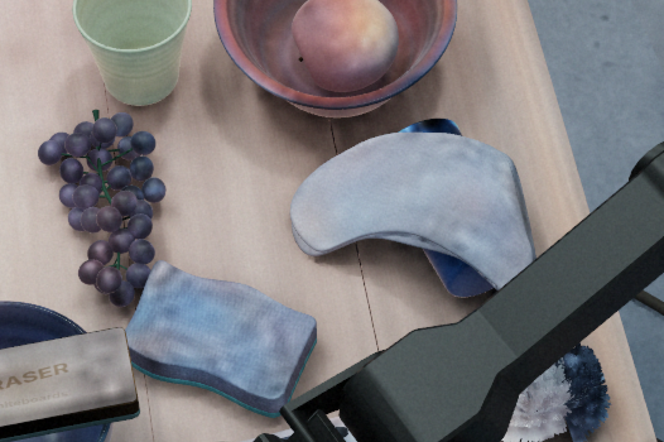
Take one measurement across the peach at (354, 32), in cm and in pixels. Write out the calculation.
Actual span ≈ 6.6 cm
Opposite edges: (305, 65), (388, 10)
Apparent span = √((388 − 305)² + (65 − 10)²) = 100 px
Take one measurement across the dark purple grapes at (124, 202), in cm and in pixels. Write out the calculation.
Actual span ≈ 6.8 cm
Opposite edges: (68, 222), (166, 189)
Apparent span = √((166 − 68)² + (222 − 189)²) = 103 px
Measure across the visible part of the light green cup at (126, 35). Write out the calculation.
Actual span ≈ 7.5 cm
Opposite edges: (90, 54), (191, 4)
Apparent span = √((191 − 90)² + (54 − 4)²) = 113 px
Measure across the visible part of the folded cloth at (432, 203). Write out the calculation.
Actual span ≈ 15.1 cm
Opposite edges: (304, 180), (529, 222)
Apparent span = √((529 − 304)² + (222 − 180)²) = 229 px
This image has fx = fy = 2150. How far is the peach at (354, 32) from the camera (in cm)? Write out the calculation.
Depth = focal length × actual span ÷ apparent span = 2150 × 6.6 ÷ 100 = 141.9 cm
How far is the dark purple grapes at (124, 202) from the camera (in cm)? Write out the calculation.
Depth = focal length × actual span ÷ apparent span = 2150 × 6.8 ÷ 103 = 141.9 cm
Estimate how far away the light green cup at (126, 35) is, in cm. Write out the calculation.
Depth = focal length × actual span ÷ apparent span = 2150 × 7.5 ÷ 113 = 142.7 cm
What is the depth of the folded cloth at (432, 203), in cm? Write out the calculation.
Depth = focal length × actual span ÷ apparent span = 2150 × 15.1 ÷ 229 = 141.8 cm
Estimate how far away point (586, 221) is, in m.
1.11
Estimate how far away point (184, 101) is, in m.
1.48
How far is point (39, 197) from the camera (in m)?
1.44
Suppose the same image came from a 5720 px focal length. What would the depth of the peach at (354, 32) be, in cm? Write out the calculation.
Depth = focal length × actual span ÷ apparent span = 5720 × 6.6 ÷ 100 = 377.5 cm
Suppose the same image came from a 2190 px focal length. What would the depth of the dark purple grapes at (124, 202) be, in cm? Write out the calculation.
Depth = focal length × actual span ÷ apparent span = 2190 × 6.8 ÷ 103 = 144.6 cm
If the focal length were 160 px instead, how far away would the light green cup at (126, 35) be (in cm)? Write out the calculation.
Depth = focal length × actual span ÷ apparent span = 160 × 7.5 ÷ 113 = 10.6 cm
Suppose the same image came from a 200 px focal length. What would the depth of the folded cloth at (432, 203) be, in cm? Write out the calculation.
Depth = focal length × actual span ÷ apparent span = 200 × 15.1 ÷ 229 = 13.2 cm
